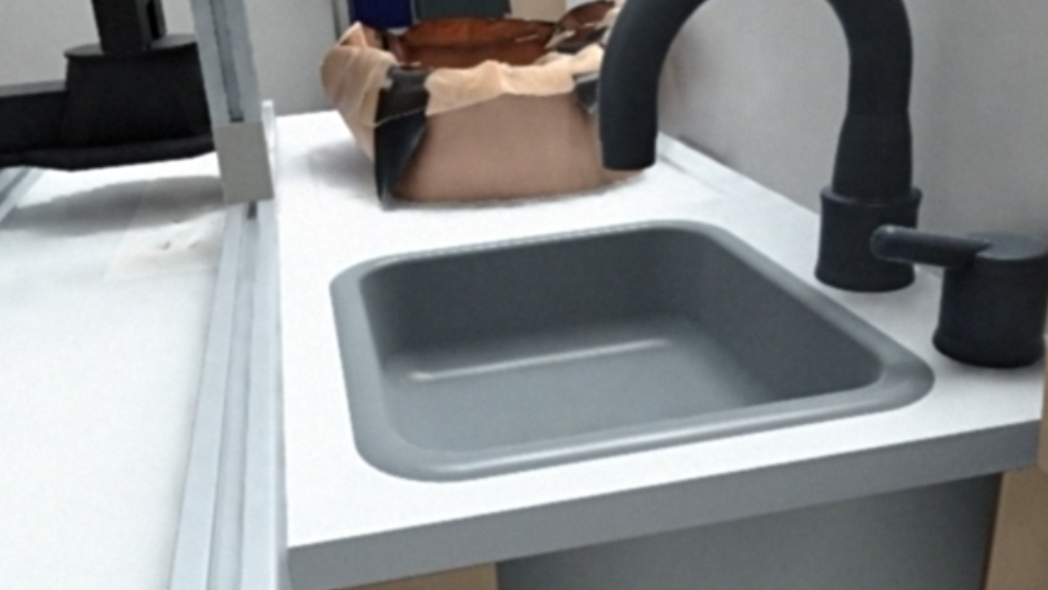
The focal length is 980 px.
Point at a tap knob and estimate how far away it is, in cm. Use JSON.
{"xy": [993, 293], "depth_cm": 34.8}
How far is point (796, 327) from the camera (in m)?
0.430
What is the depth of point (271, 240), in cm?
52.7
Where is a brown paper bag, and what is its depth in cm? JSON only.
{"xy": [475, 151], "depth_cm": 60.8}
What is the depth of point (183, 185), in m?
0.789
